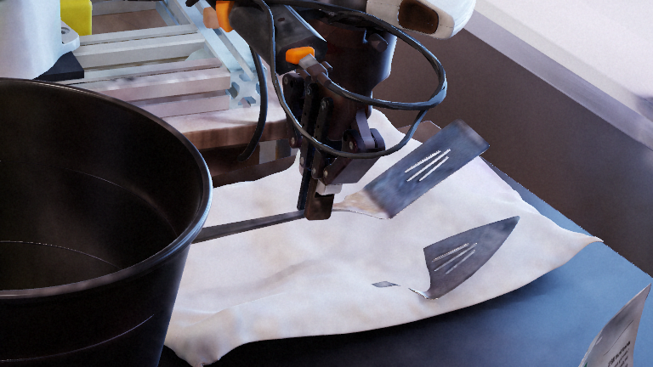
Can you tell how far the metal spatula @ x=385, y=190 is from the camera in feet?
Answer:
about 6.4 ft
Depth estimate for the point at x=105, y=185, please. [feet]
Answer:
about 5.4 ft
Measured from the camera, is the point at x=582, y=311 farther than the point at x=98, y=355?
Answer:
yes
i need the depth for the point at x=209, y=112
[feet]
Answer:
about 7.4 ft
